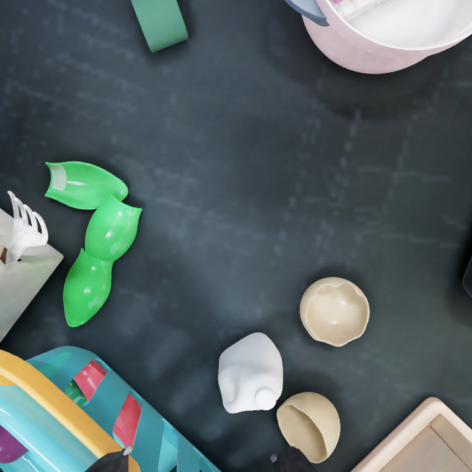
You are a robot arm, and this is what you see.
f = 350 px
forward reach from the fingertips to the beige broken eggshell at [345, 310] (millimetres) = 155
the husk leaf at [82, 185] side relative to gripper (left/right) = left
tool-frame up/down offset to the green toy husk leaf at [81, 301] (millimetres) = 46 down
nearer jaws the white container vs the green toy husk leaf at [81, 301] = white container
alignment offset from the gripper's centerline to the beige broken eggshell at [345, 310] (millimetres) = 95 to the right, then 54 down
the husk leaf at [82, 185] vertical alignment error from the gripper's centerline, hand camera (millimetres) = 32 up
